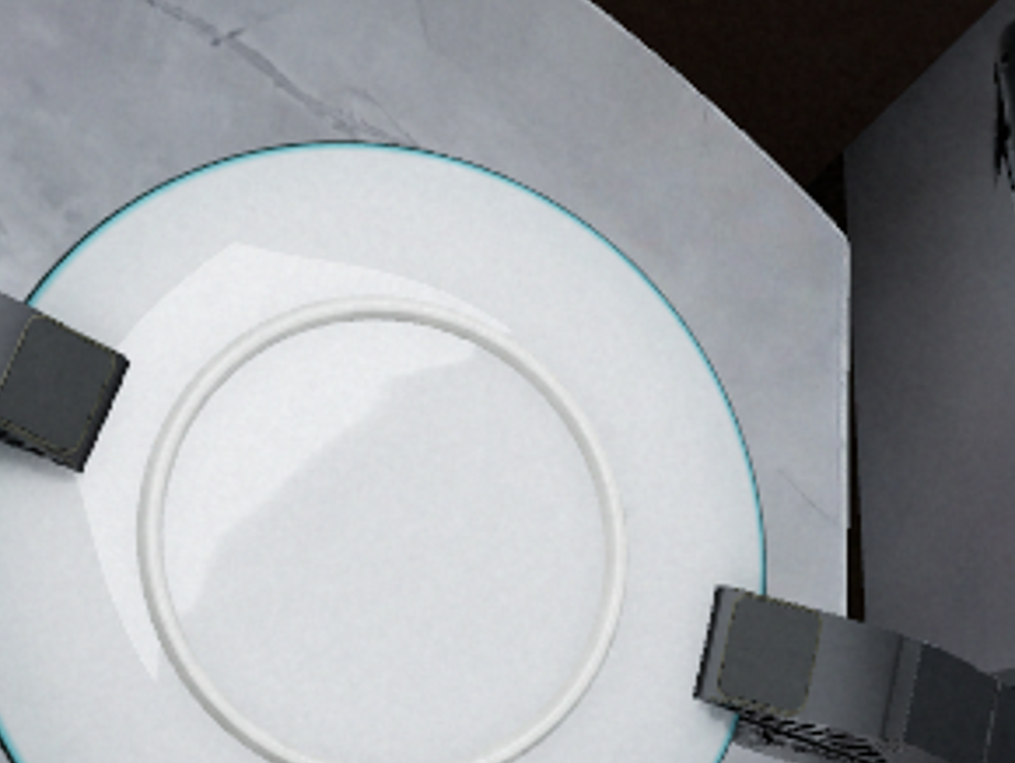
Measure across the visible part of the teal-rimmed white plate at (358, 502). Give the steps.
True span: about 16.0 cm
Edges: (102, 433), (730, 739)
Span in pixels = sqrt((730 - 102)^2 + (739 - 433)^2) = 699 px
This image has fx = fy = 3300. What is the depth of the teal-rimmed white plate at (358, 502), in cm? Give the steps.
Distance from the camera = focal length * true span / span in pixels = 3300 * 16.0 / 699 = 75.5 cm
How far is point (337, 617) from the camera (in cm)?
72.9
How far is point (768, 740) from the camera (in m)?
0.801
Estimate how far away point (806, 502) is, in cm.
127.6
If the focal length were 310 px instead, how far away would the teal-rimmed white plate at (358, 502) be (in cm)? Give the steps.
Distance from the camera = focal length * true span / span in pixels = 310 * 16.0 / 699 = 7.1 cm
